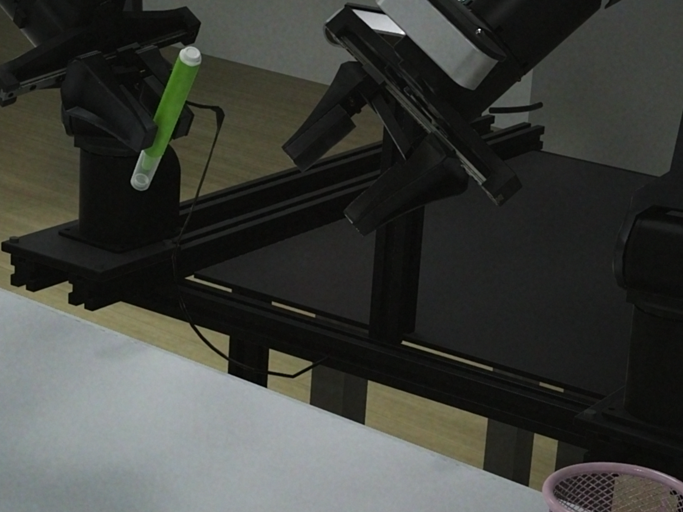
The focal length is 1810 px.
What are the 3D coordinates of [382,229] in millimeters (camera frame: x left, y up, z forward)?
(-35, 23, 1566)

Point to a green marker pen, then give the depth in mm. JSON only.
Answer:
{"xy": [186, 76], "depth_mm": 1148}

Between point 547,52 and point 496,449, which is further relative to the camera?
point 496,449

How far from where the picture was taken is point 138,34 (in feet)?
4.057

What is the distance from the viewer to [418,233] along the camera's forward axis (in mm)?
1572

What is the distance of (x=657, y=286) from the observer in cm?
132.5

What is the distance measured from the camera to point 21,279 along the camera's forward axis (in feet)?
5.454

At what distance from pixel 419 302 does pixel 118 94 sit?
0.569m

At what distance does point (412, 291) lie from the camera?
5.207 ft

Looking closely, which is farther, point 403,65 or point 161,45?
point 161,45

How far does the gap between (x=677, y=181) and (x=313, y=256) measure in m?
0.547

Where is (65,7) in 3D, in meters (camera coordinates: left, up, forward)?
(0.182, 0.163, 1.192)

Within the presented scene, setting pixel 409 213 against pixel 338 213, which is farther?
pixel 338 213

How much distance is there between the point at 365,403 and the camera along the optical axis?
179.4cm

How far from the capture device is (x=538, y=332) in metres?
1.626

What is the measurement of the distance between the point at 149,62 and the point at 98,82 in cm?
4.3

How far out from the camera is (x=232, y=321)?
1668 mm

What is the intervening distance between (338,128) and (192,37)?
21.7 cm
